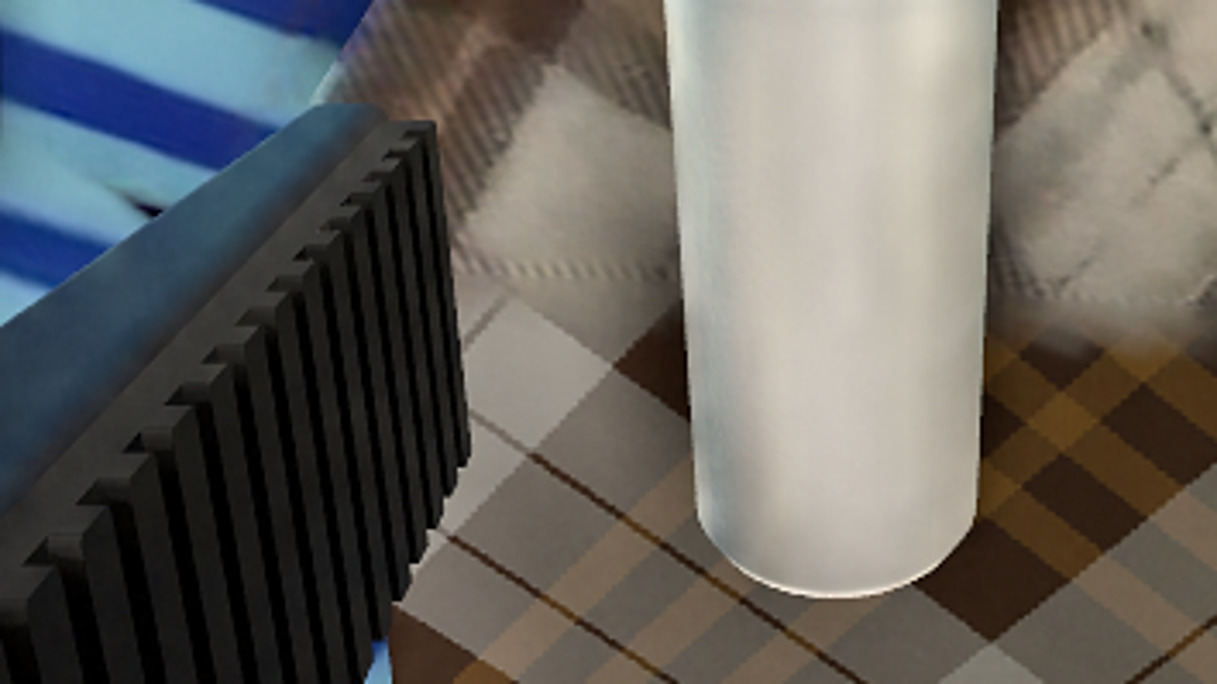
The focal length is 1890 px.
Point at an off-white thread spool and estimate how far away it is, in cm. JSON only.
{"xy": [895, 101], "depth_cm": 14.0}
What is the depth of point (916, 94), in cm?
14.0
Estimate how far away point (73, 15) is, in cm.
17.3
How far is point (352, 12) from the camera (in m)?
0.172
